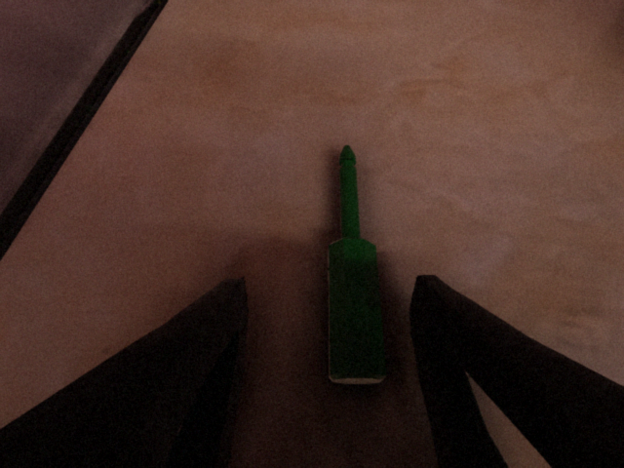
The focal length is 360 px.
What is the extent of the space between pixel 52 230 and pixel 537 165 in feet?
0.572

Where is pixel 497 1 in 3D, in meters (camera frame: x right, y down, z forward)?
(0.097, -0.121, 0.187)

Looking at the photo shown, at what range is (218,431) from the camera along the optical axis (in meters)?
0.070

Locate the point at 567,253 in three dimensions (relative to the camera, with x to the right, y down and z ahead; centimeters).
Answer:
(8.3, 0.6, 11.6)

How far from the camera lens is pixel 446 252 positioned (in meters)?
0.117

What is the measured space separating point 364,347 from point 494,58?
0.150 m

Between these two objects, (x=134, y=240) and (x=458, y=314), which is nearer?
(x=458, y=314)

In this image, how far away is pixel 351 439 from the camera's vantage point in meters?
0.091

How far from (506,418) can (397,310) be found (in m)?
0.038

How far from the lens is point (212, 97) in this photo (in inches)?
6.01

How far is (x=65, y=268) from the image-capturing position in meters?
0.115

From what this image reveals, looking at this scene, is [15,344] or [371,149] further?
[371,149]

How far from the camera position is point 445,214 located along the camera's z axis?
0.124 metres

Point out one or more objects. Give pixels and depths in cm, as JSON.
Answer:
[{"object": "green toy", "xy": [363, 299], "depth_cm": 9.4}]

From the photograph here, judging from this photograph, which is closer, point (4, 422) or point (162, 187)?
point (4, 422)

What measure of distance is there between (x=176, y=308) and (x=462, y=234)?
3.72 inches

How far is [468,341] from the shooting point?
0.065 meters

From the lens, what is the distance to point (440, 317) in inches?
3.02
